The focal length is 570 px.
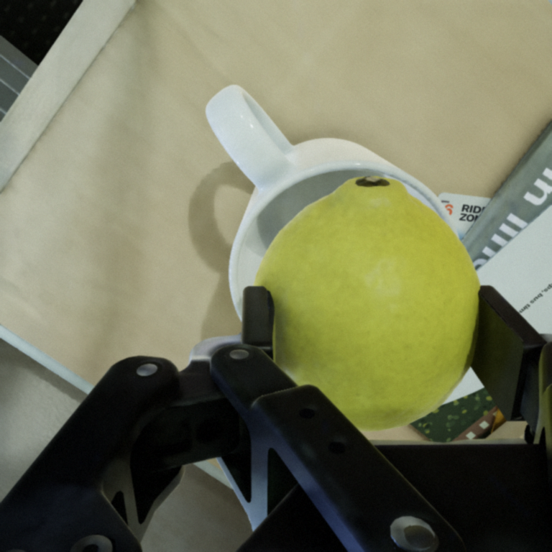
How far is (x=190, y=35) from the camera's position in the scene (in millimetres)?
284

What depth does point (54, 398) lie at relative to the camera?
517 millimetres

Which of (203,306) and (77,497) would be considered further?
(203,306)

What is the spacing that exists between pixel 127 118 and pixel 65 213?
0.214 feet

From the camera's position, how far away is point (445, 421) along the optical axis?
37.1 centimetres

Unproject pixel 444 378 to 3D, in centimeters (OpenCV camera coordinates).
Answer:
(4.4, 2.7, 14.9)

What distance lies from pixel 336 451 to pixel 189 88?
0.818 ft

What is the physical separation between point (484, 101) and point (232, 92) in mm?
153

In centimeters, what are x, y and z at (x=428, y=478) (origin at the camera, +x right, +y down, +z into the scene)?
(2.3, 3.1, 8.7)

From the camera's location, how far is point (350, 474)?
79 mm

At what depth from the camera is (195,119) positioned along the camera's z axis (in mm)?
300

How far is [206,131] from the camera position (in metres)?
0.302

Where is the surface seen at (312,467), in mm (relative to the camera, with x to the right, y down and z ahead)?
(5, 27, 81)

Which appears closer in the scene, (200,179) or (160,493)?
(160,493)

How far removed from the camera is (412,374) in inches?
5.63

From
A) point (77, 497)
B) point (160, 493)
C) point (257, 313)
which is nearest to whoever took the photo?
point (77, 497)

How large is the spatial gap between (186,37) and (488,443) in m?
0.252

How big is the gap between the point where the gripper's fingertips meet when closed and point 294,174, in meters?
0.065

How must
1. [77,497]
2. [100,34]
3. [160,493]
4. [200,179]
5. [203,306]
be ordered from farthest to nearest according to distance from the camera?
[203,306] > [200,179] > [100,34] > [160,493] > [77,497]

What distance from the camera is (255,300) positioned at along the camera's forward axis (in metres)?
0.149

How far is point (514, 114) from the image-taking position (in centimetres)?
30.1

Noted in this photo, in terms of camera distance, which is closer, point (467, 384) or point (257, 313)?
point (257, 313)

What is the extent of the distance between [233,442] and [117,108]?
0.228 meters

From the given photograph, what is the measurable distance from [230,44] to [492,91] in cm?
13.8

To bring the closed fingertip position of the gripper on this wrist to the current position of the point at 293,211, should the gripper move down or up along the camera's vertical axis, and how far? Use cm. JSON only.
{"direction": "up", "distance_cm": 4.5}

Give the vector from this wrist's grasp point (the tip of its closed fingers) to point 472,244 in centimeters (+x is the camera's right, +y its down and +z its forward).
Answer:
(8.6, -2.8, 15.4)

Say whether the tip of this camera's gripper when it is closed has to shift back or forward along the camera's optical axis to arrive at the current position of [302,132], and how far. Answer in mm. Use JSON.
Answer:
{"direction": "forward", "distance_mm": 133}
